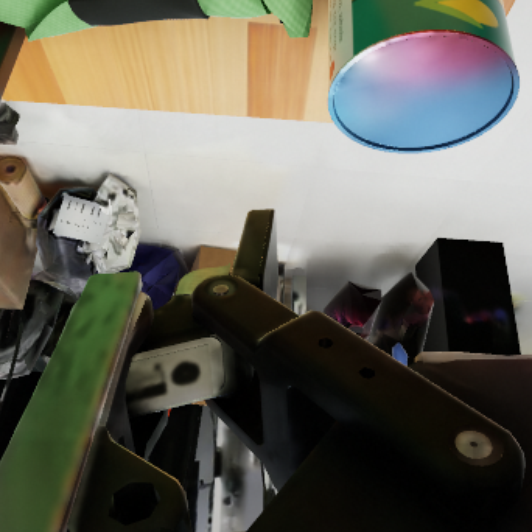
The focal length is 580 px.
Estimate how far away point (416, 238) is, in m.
1.75
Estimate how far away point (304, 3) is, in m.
0.21
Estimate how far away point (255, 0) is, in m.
0.21
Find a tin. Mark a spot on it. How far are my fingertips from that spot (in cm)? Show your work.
Where the fingertips would meet: pixel (430, 213), depth: about 16.9 cm
Tin: pixel (405, 10), depth: about 17.8 cm
Forward = object depth - fingertip depth = 17.8 - 16.9 = 0.9 cm
Right of the fingertips: about -0.6 cm
Down from the fingertips: about -6.2 cm
Straight-line distance = sqrt(forward^2 + right^2 + down^2) = sqrt(0.9^2 + (-0.6)^2 + (-6.2)^2) = 6.3 cm
